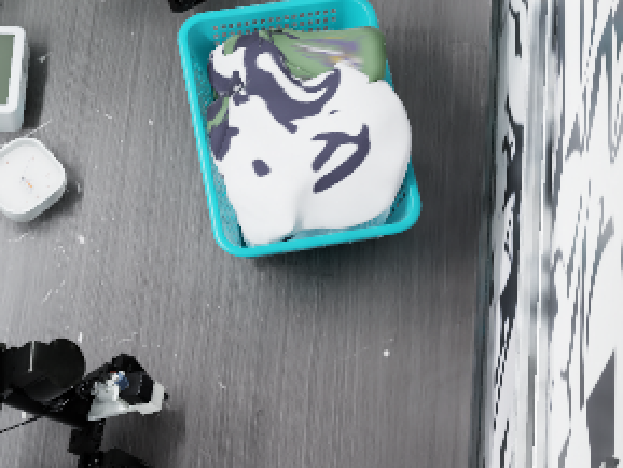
### Camera distance of the white patterned cloth seen at x=339, y=182? Measure in centimetres.
225 cm.

### In this picture, how far from the camera is point x=117, y=154? Measure in centimetres.
240 cm.

### Tell me the distance from the viewpoint to the white digital timer seen at x=1, y=98. Measure in centimetres.
236 cm.

### Measure how far the white digital timer seen at x=1, y=98 and the white patterned cloth seen at x=339, y=182 are from each other. Measure in centimetres.
47 cm.

